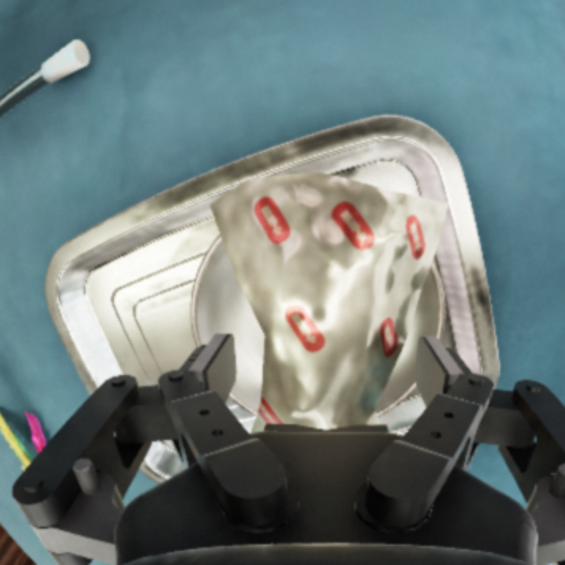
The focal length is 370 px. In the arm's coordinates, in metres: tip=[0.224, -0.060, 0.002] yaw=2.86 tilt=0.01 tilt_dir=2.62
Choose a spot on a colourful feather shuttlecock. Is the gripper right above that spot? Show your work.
Colourful feather shuttlecock: at (15, 440)
Where the gripper would land: (324, 316)
Offset right in the image ≈ -0.239 m
Offset up in the image ≈ -0.098 m
Image right, in the arm's axes = (cos(yaw), sin(yaw)) = (cos(2.86), sin(2.86)) = (-0.961, 0.278)
Image up, in the arm's axes = (-sin(yaw), cos(yaw)) = (-0.278, -0.961)
Move = offset right × image right + offset up × image up = -0.239 × (-0.961, 0.278) + (-0.098) × (-0.278, -0.961) = (0.257, 0.028) m
Goal = tip + move = (0.224, -0.060) + (0.257, 0.028) = (0.481, -0.032) m
Length of the move = √(0.257² + 0.028²) = 0.259 m
Lined up (within 0.02 m)? 0.259 ≥ 0.02, so no
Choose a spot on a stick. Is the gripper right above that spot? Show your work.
Stick: at (7, 105)
Where the gripper would land: (324, 316)
Offset right in the image ≈ -0.206 m
Offset up in the image ≈ 0.139 m
Image right, in the arm's axes = (cos(yaw), sin(yaw)) = (cos(2.86), sin(2.86)) = (-0.961, 0.278)
Image up, in the arm's axes = (-sin(yaw), cos(yaw)) = (-0.278, -0.961)
Move = offset right × image right + offset up × image up = -0.206 × (-0.961, 0.278) + 0.139 × (-0.278, -0.961) = (0.159, -0.191) m
Goal = tip + move = (0.224, -0.060) + (0.159, -0.191) = (0.383, -0.251) m
Length of the move = √(0.159² + (-0.191)²) = 0.249 m
Lined up (within 0.02 m)? 0.249 ≥ 0.02, so no
